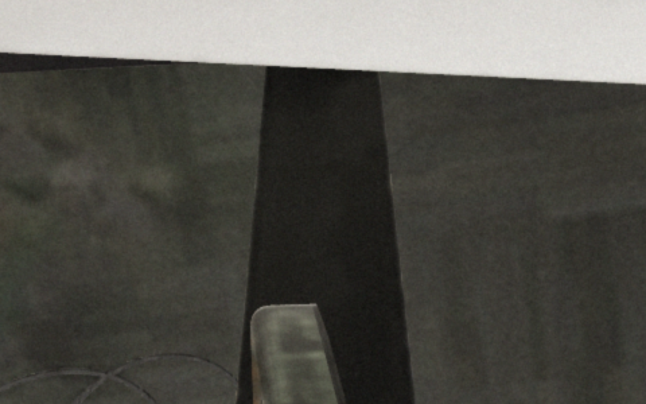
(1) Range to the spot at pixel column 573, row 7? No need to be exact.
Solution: Approx. 29 centimetres
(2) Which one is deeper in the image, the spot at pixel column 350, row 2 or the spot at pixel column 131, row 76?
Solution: The spot at pixel column 131, row 76
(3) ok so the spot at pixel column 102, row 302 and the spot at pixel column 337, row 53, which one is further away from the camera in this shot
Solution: The spot at pixel column 102, row 302
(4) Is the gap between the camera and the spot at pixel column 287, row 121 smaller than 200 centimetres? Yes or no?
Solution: Yes
